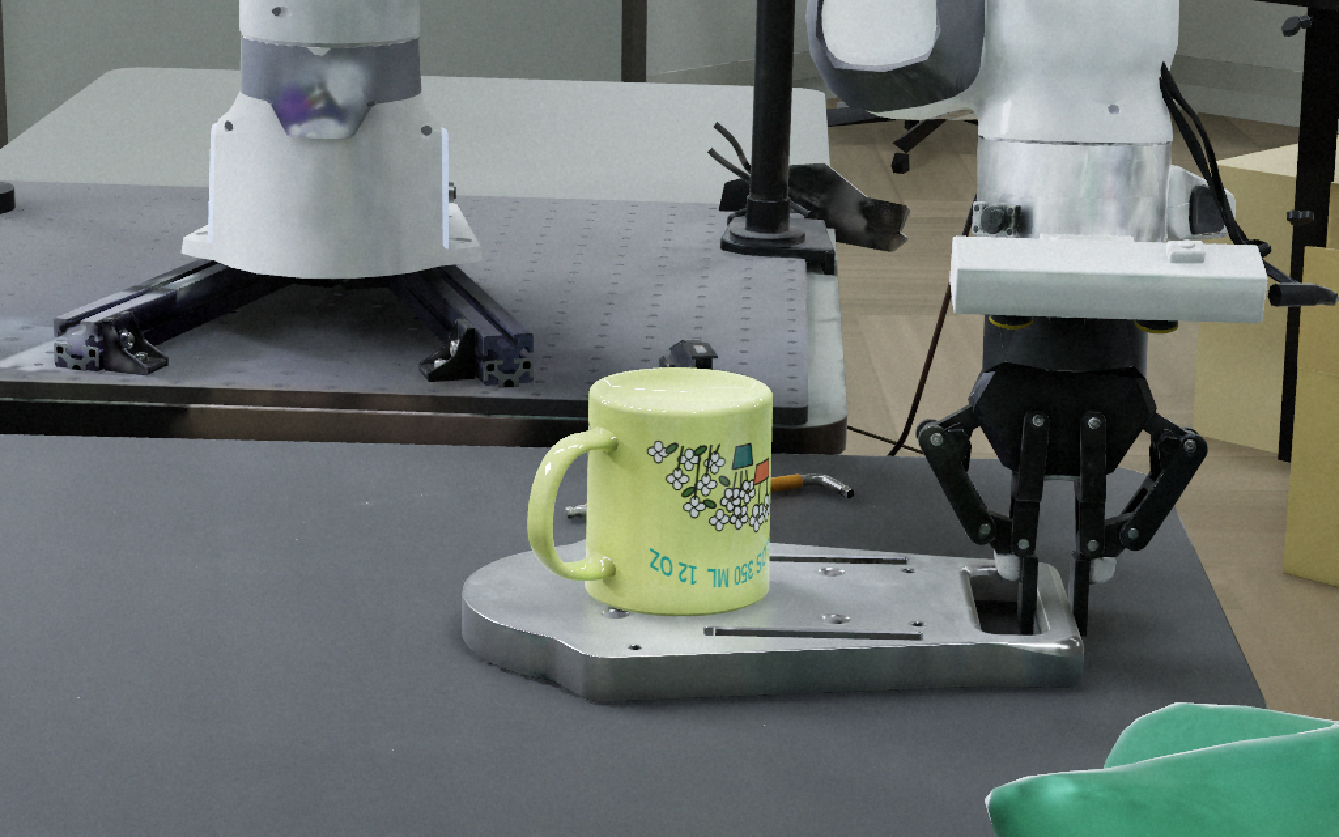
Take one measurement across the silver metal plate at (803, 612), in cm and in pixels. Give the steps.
True size ≈ 27.9 cm
Opposite edges: (461, 629), (1072, 610)
Apparent size = √((1072 − 461)² + (629 − 610)²) = 611 px
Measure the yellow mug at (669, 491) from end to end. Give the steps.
True size ≈ 11.1 cm
Opposite edges: (531, 489), (770, 494)
Apparent size = √((770 − 531)² + (494 − 489)²) = 239 px
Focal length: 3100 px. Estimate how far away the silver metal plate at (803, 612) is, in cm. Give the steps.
Depth = focal length × true size ÷ apparent size = 3100 × 27.9 ÷ 611 = 141.6 cm
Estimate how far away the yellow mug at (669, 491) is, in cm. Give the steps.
Depth = focal length × true size ÷ apparent size = 3100 × 11.1 ÷ 239 = 144.0 cm
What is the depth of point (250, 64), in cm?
189.6
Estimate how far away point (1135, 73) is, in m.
1.369
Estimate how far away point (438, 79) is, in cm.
299.2
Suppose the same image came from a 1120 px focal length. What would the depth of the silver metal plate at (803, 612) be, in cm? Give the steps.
Depth = focal length × true size ÷ apparent size = 1120 × 27.9 ÷ 611 = 51.1 cm
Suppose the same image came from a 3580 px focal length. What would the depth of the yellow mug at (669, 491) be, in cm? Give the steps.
Depth = focal length × true size ÷ apparent size = 3580 × 11.1 ÷ 239 = 166.3 cm
